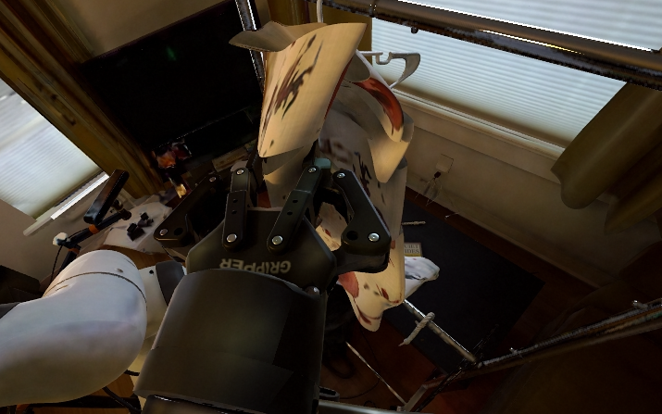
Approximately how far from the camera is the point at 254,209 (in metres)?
0.17

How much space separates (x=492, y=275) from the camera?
138.9 centimetres

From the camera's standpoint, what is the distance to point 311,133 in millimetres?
182

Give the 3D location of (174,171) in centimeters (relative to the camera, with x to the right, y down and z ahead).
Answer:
(-104.4, -23.0, 174.2)

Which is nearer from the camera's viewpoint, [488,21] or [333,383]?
[488,21]

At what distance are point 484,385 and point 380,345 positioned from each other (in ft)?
1.57

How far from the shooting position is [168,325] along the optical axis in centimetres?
10.4

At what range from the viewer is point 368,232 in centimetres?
15.1

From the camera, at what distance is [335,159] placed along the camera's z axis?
276mm

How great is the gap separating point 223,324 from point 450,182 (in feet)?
6.50

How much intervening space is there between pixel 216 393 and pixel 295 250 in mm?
74

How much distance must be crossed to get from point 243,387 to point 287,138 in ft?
0.43

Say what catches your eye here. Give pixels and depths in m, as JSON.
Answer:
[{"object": "white plastic hanger", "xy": [412, 65], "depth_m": 0.612}, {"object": "chrome clothes rack", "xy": [643, 64], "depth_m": 0.252}]

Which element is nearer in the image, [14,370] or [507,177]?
[14,370]

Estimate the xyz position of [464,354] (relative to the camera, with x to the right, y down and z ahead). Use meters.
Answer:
(0.328, 0.387, 0.847)

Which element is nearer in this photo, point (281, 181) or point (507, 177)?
point (281, 181)

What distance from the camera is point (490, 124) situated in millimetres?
1431

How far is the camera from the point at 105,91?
1.37 meters
